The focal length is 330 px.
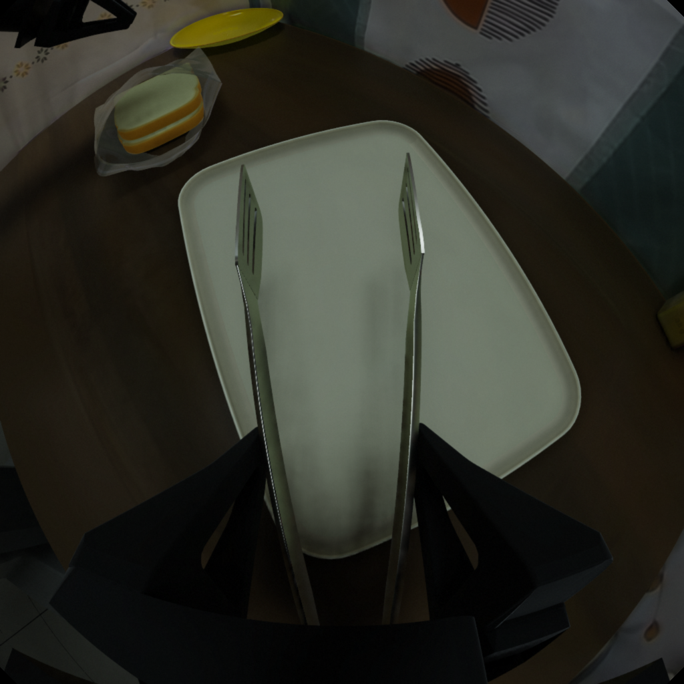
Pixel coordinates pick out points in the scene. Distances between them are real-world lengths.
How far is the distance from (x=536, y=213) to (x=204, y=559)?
1.242ft

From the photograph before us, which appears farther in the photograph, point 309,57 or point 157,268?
point 309,57

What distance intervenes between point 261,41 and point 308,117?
279 millimetres

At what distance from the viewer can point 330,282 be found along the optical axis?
0.702 feet

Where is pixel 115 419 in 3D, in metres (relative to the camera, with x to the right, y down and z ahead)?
(-0.158, 0.054, 0.185)

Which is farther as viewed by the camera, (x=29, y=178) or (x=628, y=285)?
(x=29, y=178)

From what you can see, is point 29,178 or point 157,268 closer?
point 157,268

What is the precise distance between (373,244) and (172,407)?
0.177 metres

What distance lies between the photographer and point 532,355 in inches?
7.98

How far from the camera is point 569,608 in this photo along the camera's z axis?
5.77 inches

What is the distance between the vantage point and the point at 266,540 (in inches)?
6.59

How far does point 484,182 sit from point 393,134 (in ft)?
0.318

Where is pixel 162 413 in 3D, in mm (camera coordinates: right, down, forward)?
(-118, 47, 188)

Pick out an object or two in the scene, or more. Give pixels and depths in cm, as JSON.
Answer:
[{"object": "white bread slice", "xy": [174, 129], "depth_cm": 25.4}, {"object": "yellow plate", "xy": [247, 18], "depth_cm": 37.5}, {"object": "clear plastic bag", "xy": [121, 158], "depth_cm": 24.4}]

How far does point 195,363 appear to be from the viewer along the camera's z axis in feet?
0.651

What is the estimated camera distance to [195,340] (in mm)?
203

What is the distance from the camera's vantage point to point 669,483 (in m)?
0.173

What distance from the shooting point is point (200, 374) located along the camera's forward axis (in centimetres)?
19.7
